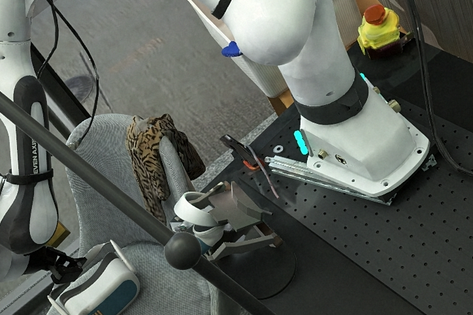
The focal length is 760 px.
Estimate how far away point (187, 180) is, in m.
1.513
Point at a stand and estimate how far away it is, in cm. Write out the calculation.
Position in the image: (262, 266)
Opposite edges: (203, 195), (279, 293)
Apparent size = √((279 - 203)² + (293 - 195)²) = 124 px
Physical size ≈ 20.4 cm
Depth = focal length · physical size / apparent size = 760 · 20.4 / 124 = 125.0 cm
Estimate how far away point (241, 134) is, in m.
2.675
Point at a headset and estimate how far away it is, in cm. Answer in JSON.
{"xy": [85, 309], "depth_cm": 167.6}
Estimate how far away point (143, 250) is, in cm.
185.4
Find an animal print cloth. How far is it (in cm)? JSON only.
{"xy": [148, 173], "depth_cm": 158.7}
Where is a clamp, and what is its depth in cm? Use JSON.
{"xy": [233, 143], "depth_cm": 145.2}
